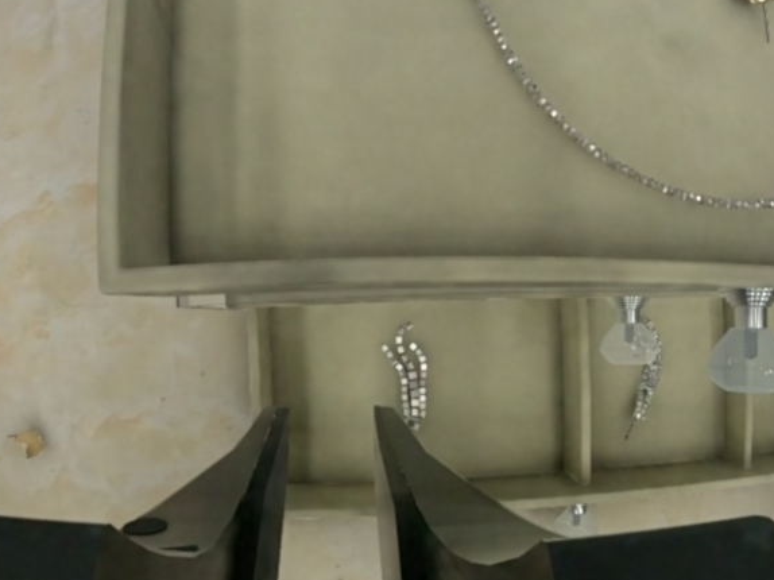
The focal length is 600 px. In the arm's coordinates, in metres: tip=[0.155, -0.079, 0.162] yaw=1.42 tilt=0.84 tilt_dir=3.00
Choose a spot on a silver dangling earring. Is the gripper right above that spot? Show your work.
Silver dangling earring: pixel (422, 374)
Where the gripper would land: (331, 367)
Error right in the image ≈ 0.032 m
Error up in the image ≈ -0.002 m
Image right, in the arm's axes = (cos(yaw), sin(yaw)) = (cos(1.42), sin(1.42)) = (0.150, 0.989)
Image up, in the arm's axes = (-sin(yaw), cos(yaw)) = (-0.989, 0.150)
Move = error right × image right + error up × image up = 0.032 × (0.150, 0.989) + (-0.002) × (-0.989, 0.150) = (0.007, 0.031) m
Goal = tip + move = (0.155, -0.079) + (0.007, 0.031) = (0.162, -0.048) m
Distance to move = √(0.007² + 0.031²) = 0.032 m
Lined up (within 0.02 m)? 0.032 ≥ 0.02, so no
